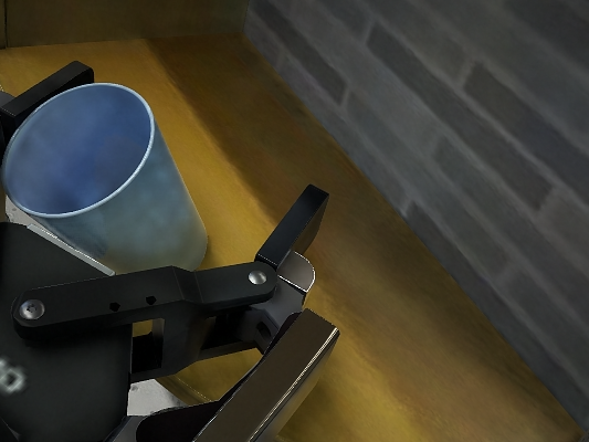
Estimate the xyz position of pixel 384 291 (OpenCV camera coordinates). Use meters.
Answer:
(0.034, 0.026, 0.272)

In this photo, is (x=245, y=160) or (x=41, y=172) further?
(x=245, y=160)

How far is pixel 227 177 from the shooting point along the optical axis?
299 millimetres

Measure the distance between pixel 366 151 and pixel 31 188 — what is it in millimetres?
149

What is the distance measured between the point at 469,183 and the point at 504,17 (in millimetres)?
61

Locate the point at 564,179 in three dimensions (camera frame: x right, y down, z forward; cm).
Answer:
(8.7, -1.3, 23.4)

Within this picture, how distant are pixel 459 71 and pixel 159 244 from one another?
0.409ft

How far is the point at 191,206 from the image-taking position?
0.246m

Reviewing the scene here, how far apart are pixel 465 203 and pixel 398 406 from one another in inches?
3.27

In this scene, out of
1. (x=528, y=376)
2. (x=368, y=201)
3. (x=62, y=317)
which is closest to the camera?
(x=62, y=317)

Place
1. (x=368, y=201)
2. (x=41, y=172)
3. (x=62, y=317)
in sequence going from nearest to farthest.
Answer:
(x=62, y=317) < (x=41, y=172) < (x=368, y=201)

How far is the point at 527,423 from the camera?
242 millimetres

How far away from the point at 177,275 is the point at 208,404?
3.4cm

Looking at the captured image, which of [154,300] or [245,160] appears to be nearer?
[154,300]

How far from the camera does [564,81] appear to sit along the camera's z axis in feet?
0.745

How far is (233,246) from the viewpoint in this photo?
0.887 feet

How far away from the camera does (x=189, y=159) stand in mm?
302

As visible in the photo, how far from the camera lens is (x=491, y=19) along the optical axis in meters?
0.247

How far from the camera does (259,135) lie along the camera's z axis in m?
0.326

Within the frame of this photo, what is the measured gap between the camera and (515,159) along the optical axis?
249 millimetres

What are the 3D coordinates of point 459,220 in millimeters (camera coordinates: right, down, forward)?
(63, 0, 279)

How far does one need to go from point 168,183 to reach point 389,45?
121 mm

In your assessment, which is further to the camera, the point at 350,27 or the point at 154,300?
the point at 350,27
